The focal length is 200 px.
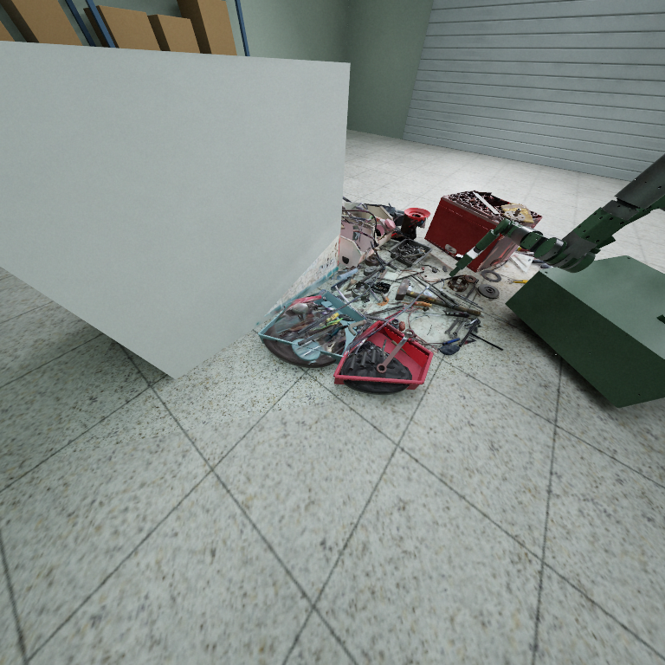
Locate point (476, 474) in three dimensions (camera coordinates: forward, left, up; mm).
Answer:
(586, -432, -424)

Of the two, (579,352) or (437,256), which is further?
(437,256)

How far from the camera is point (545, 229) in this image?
154.4 centimetres

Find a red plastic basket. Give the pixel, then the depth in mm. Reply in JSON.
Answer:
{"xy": [420, 363], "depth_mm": 779}

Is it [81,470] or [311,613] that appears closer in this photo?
[311,613]

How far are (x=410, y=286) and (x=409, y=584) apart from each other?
1.08 metres

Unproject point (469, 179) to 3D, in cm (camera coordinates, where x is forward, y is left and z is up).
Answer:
(221.0, -155.1, 172.7)

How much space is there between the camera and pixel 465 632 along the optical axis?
42.0 centimetres

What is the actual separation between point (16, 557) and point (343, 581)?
0.78 meters

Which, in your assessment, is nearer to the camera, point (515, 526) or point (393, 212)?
point (515, 526)

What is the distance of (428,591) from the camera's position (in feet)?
1.48

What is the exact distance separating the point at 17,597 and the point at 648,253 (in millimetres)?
3261

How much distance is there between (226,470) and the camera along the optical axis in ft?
1.89

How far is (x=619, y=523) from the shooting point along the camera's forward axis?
1.738 ft

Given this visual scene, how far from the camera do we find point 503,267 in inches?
47.89

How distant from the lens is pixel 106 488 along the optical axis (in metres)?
0.54

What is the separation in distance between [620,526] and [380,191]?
237.5cm

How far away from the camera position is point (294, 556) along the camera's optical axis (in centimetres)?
47.8
